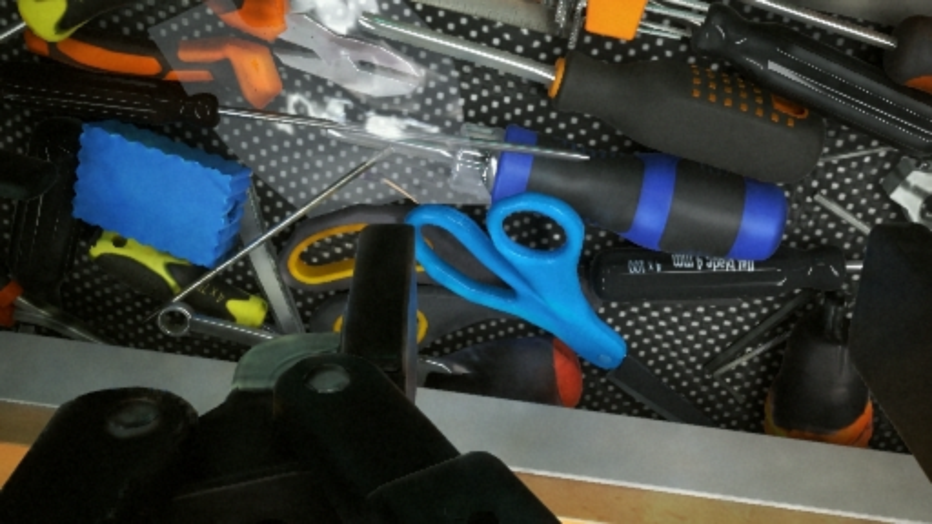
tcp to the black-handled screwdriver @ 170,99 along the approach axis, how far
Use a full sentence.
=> The black-handled screwdriver @ 170,99 lies ahead of the gripper tips, along the gripper axis, by 26.6 cm.
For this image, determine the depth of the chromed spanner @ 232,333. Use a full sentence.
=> The chromed spanner @ 232,333 has a depth from the camera of 46.8 cm.
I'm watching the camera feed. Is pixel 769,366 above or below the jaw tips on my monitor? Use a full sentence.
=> In the shot, pixel 769,366 is below the jaw tips.
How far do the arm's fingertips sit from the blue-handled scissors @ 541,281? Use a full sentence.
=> The gap between the jaw tips and the blue-handled scissors @ 541,281 is about 28.6 cm.
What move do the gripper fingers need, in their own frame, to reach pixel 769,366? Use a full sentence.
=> From the current fingertip position, pixel 769,366 is reached by moving 12.3 cm right, 19.1 cm down and 27.7 cm forward.
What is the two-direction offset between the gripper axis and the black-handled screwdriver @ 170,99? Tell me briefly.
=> Shift 12.7 cm left and 5.8 cm down.
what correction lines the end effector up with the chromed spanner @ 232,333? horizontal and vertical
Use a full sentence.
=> Depth aside, aligning with the chromed spanner @ 232,333 needs a move of 11.3 cm left and 16.1 cm down.
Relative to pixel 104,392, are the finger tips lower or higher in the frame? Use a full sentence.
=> In the frame, the finger tips appear higher than pixel 104,392.
